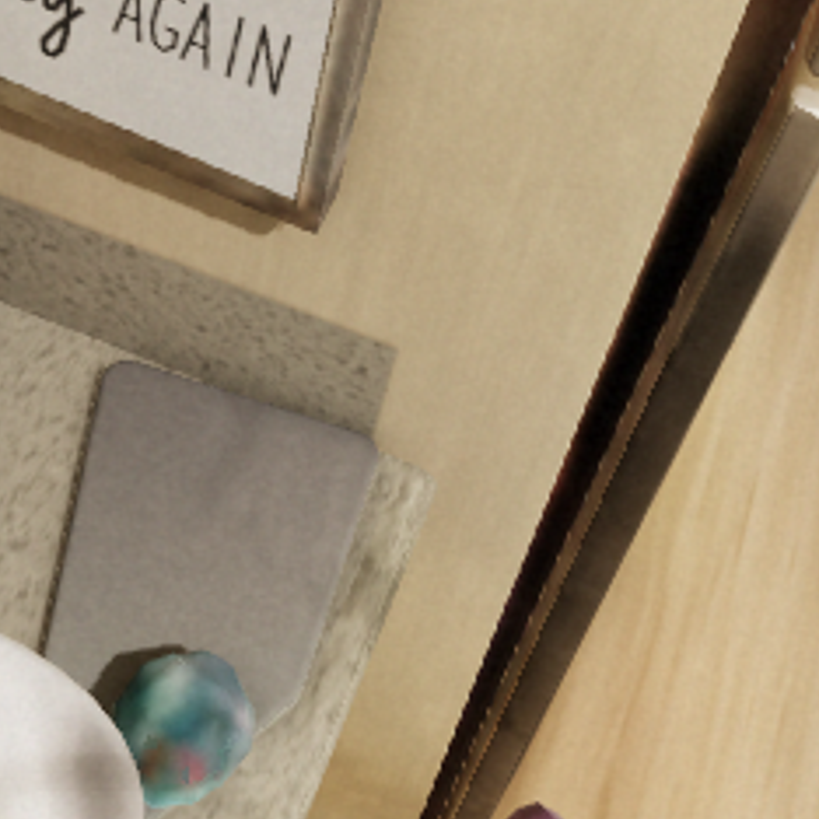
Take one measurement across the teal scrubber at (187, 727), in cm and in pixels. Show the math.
True size ≈ 6.9 cm
Endpoints: (158, 658), (213, 790)
Size in pixels = sqrt((213 - 158)^2 + (790 - 658)^2) = 143 px
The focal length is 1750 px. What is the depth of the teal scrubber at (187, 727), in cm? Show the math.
Distance from the camera = focal length * true size / size in pixels = 1750 * 6.9 / 143 = 84.4 cm
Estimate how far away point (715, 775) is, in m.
1.872
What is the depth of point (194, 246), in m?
0.949
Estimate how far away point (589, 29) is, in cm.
76.1
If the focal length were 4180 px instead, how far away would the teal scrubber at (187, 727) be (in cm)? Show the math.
Distance from the camera = focal length * true size / size in pixels = 4180 * 6.9 / 143 = 201.7 cm
